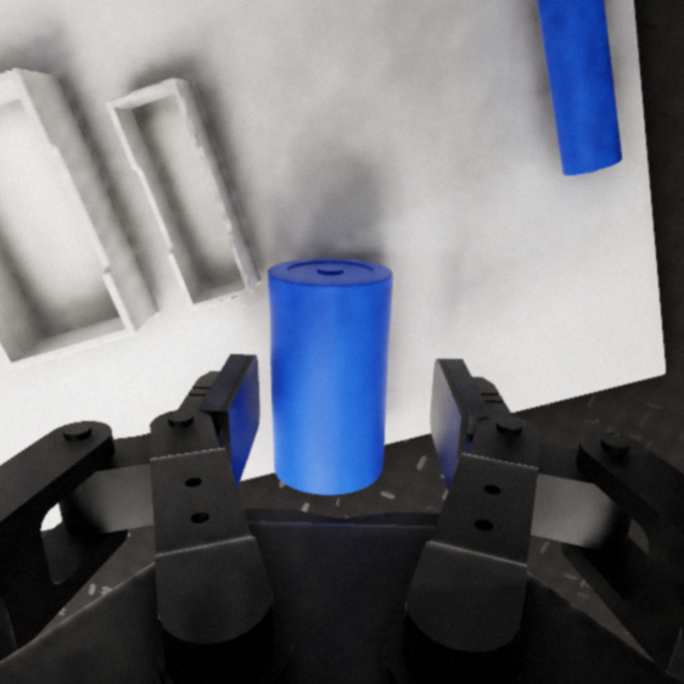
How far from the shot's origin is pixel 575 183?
6.33 inches

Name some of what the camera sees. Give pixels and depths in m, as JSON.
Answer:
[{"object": "large blue cylinder", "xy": [349, 307], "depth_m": 0.139}, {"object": "narrow blue cylinder", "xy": [566, 0], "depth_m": 0.135}]

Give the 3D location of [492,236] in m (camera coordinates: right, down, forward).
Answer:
(0.042, -0.029, 0.166)

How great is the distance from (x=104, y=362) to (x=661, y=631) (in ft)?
0.517

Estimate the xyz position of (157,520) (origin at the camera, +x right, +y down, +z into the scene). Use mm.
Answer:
(-25, 24, 77)

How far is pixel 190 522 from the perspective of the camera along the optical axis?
3.01 inches

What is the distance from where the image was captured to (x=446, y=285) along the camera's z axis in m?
0.170

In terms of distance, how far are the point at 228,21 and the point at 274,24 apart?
1.1 cm

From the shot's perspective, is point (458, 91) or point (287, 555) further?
point (458, 91)

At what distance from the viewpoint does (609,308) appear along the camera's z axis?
17.2 cm

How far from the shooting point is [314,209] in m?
0.163

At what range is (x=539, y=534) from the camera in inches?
4.40

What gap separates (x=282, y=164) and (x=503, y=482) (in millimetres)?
108

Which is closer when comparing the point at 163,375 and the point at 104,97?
the point at 104,97

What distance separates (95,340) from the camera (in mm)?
155

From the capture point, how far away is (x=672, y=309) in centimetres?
17.9

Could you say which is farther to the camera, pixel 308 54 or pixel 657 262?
pixel 657 262
